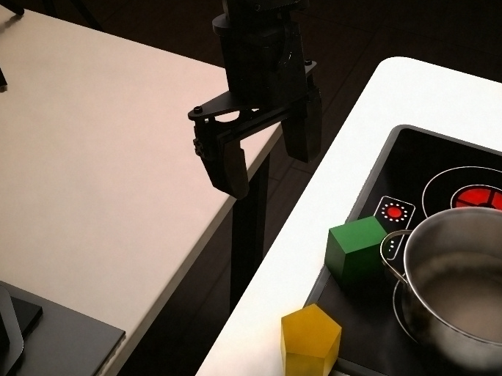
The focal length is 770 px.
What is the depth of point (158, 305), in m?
0.712
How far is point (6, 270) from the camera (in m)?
0.718
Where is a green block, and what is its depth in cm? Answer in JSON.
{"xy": [355, 250], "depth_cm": 54.1}
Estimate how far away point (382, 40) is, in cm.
187.2
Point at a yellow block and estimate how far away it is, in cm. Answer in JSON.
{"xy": [316, 329], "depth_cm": 48.5}
